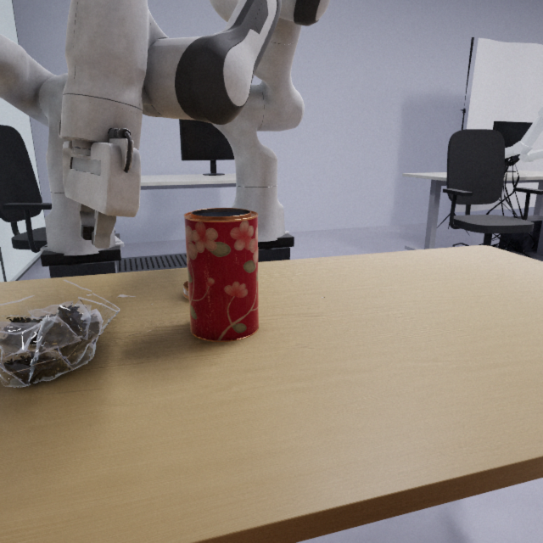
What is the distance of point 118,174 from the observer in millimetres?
443

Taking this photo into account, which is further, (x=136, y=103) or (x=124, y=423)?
(x=136, y=103)

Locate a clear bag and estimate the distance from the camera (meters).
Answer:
[97, 309], 0.516 meters

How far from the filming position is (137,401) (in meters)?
0.459

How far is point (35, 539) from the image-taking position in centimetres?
29.9

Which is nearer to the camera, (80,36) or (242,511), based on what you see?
(242,511)

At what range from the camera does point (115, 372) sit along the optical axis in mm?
517

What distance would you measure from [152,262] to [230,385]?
0.925m

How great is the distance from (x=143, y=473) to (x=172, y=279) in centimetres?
54.7

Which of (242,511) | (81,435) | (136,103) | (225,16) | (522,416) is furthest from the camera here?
(225,16)

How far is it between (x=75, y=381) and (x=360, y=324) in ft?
1.305

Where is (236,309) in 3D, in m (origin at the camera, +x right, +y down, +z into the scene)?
(-0.048, 0.052, 0.589)

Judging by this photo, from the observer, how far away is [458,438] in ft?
1.318

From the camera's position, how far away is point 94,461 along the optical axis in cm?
37.2

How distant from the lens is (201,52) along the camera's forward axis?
48.2 cm

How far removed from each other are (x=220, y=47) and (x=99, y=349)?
40.8cm

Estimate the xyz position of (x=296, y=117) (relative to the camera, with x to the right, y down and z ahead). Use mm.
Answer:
(64, -392, 1095)

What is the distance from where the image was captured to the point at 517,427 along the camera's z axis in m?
0.418
